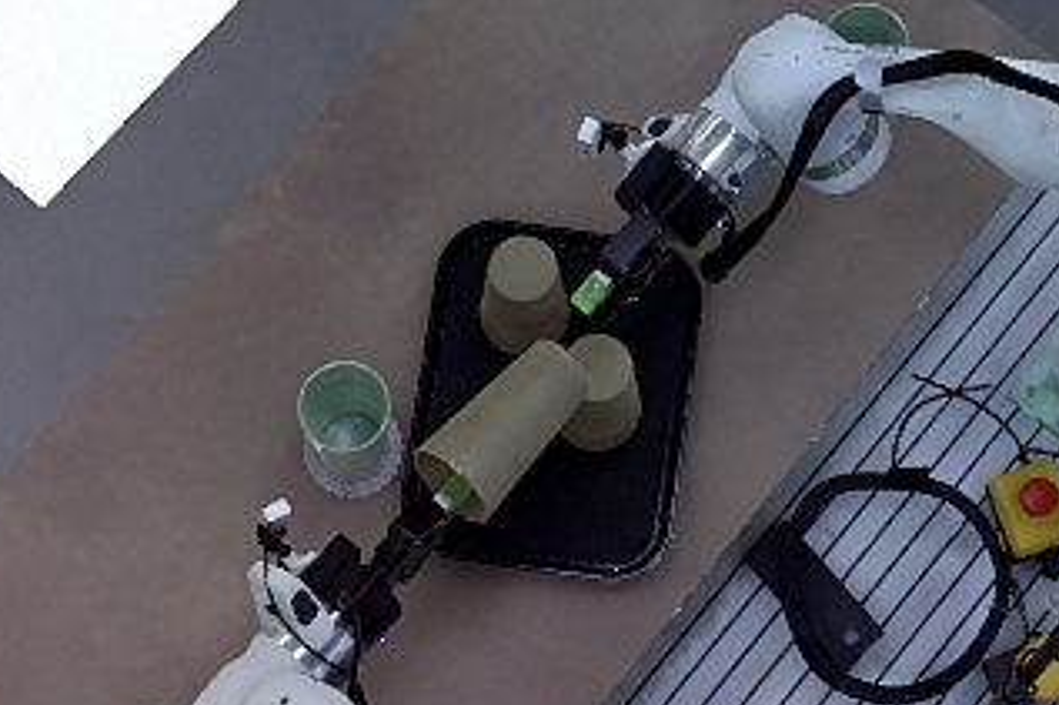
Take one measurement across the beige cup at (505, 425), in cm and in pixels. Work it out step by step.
True span: about 7.5 cm
Edge pixels: (477, 397), (537, 457)
Span in the image = sqrt((537 - 477)^2 + (457 - 397)^2) = 85 px
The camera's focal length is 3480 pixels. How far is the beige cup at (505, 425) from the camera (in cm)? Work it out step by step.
Distance = focal length * true span / span in the image = 3480 * 7.5 / 85 = 307.1 cm
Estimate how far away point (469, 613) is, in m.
3.379
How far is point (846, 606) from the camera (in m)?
3.509
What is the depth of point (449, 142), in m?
3.555
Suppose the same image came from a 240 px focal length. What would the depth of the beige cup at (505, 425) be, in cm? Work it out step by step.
Distance = focal length * true span / span in the image = 240 * 7.5 / 85 = 21.2 cm
